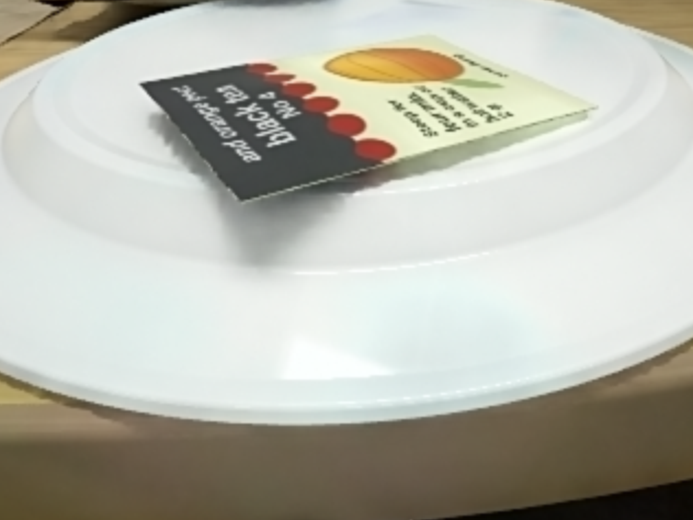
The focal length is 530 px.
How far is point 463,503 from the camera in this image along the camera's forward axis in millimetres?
73

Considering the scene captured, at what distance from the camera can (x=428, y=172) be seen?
7.6 cm

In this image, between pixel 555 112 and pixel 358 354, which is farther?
pixel 555 112

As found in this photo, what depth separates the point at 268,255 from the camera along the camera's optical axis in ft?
0.23

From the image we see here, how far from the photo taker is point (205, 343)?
0.212 feet

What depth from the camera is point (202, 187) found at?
0.08 meters

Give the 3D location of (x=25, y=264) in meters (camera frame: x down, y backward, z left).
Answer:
(0.000, -0.079, 0.044)

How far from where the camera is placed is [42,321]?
7.1 centimetres

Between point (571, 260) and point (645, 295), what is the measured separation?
0.01 metres

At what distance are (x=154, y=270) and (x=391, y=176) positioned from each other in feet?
0.11

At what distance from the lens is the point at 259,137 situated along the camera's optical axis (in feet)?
0.26

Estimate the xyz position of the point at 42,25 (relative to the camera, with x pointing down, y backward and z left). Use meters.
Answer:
(-0.086, -0.203, 0.109)

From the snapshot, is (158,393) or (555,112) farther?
(555,112)

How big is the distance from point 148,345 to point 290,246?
0.02 meters

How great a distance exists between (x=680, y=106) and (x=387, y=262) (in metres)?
0.07

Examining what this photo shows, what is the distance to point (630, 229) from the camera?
72 mm

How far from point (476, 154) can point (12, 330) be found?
6.6cm

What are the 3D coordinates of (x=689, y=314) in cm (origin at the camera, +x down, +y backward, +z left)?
(0.7, -6.2, -4.2)

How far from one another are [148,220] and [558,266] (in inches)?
2.21

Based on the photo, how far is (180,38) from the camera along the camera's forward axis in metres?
0.14

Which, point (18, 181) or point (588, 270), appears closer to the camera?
point (588, 270)
